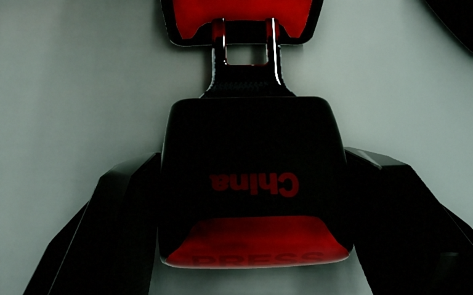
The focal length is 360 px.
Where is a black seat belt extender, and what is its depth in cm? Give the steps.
Pixel: (289, 174)
Opposite edges: (163, 144), (342, 142)
Apparent size = √((342 − 163)² + (144 − 142)²) = 179 px
Real size ≈ 4.5 cm
Distance from the camera = focal length × real size / apparent size = 360 × 4.5 / 179 = 9.1 cm
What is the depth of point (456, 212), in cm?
11.5
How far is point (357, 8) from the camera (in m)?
0.14
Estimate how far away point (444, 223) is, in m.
0.06
